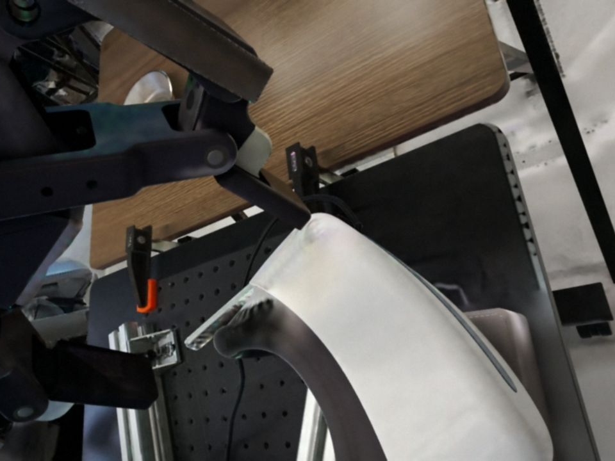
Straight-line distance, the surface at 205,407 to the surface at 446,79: 15.3 in.
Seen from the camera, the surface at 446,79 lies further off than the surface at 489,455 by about 8.5 in.
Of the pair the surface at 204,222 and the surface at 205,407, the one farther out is the surface at 204,222.
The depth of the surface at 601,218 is 30.7 in.
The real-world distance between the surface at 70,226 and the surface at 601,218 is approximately 34.4 in.
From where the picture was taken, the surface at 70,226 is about 4.5 in away.
